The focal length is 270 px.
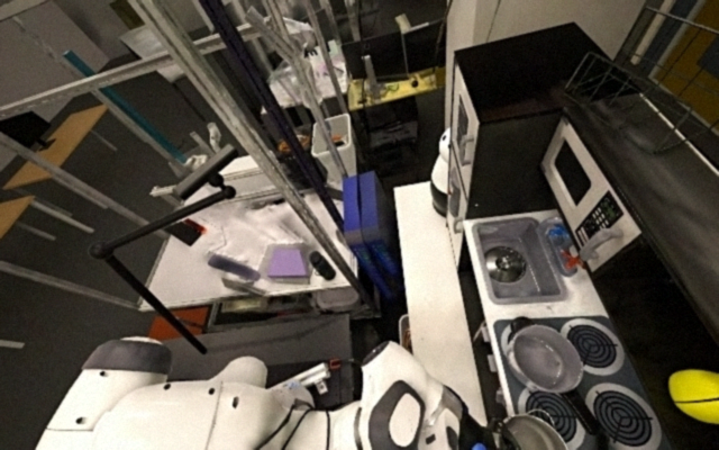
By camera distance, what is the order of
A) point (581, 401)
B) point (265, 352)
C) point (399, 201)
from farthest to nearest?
point (399, 201)
point (265, 352)
point (581, 401)

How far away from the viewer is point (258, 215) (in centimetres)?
201.8

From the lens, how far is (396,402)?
1.343 feet

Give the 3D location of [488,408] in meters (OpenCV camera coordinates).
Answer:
(0.450, 0.642, 0.929)

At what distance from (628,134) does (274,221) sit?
1.847 metres

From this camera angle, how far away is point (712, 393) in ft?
1.096

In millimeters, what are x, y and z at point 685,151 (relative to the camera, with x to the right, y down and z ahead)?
(504, -114, 410)

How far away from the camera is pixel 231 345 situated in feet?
3.749

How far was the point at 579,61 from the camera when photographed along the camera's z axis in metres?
0.574

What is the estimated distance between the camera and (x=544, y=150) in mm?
606

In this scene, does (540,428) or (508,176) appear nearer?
(540,428)

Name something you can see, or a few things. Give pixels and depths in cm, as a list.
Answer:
- microwave door [584,203]: 49.3 cm
- grey pot [549,350]: 61.6 cm
- white door [463,138]: 63.0 cm

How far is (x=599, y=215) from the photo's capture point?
45.7 cm

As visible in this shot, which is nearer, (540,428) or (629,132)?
(629,132)

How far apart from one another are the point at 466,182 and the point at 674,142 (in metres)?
0.395

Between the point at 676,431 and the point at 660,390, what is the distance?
0.048m

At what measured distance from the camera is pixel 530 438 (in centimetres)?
54.7

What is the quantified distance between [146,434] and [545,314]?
2.569 ft
